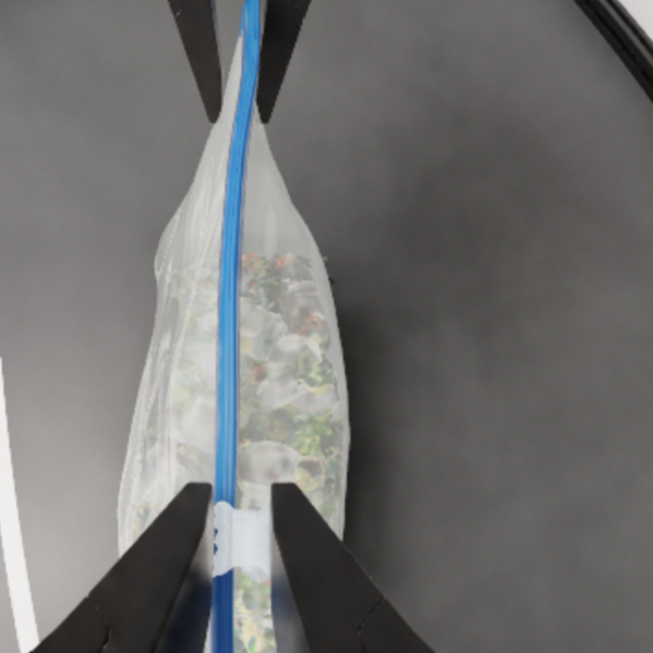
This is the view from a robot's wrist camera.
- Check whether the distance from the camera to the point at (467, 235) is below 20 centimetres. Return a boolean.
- false
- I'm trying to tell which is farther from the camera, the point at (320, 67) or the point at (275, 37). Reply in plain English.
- the point at (320, 67)
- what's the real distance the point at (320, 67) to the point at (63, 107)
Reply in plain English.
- Estimated: 15.1 centimetres.
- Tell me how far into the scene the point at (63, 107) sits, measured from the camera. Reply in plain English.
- About 35.0 centimetres from the camera.
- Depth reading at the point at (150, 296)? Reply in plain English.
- Looks like 29.8 centimetres.
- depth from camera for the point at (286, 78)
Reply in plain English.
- Approximately 36.9 centimetres.
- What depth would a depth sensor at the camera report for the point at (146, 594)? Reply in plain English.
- The point at (146, 594) sits about 7.2 centimetres away.
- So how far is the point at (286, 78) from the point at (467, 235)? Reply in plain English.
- About 14.1 centimetres apart.
